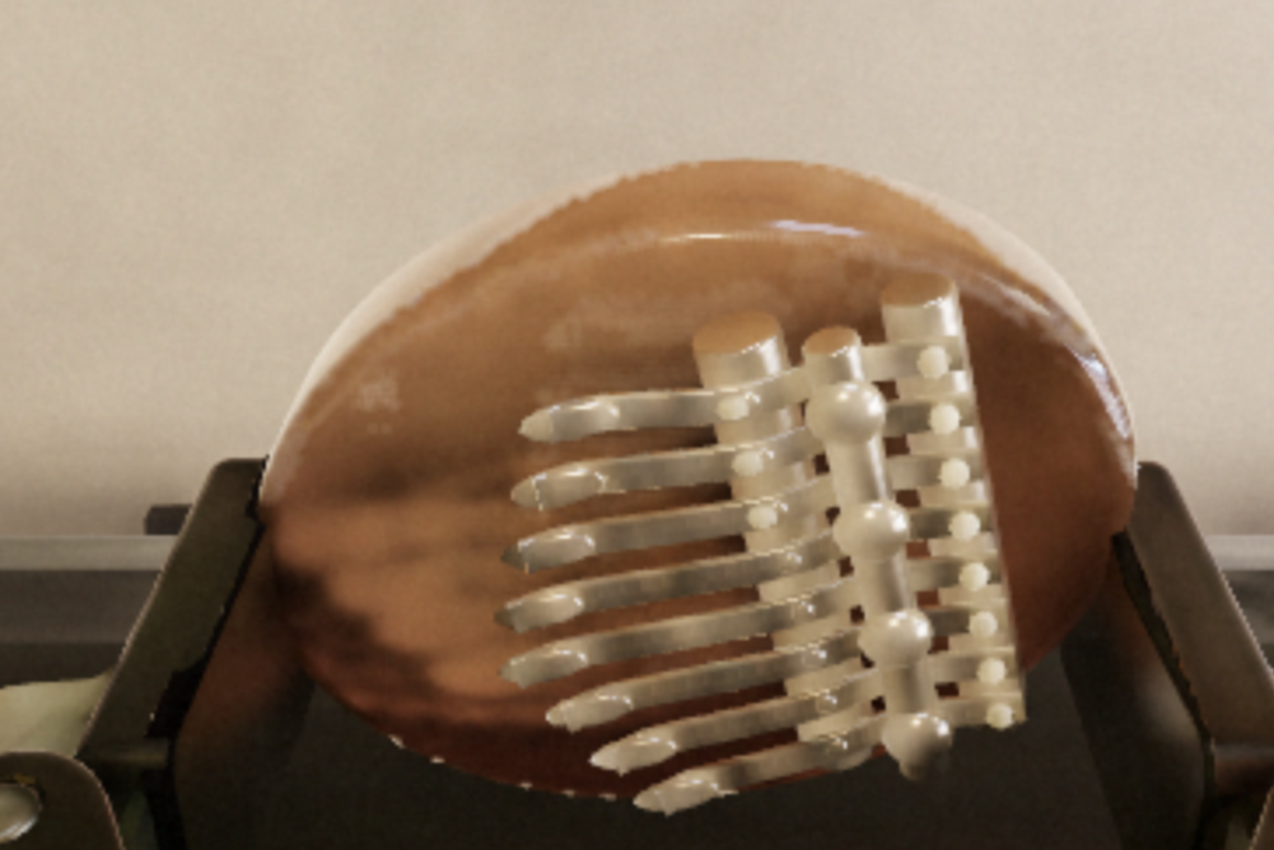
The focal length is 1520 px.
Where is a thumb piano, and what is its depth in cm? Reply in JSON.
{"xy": [785, 376], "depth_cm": 10.5}
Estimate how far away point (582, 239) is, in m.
0.109
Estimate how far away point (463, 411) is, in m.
0.114
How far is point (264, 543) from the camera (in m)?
0.119
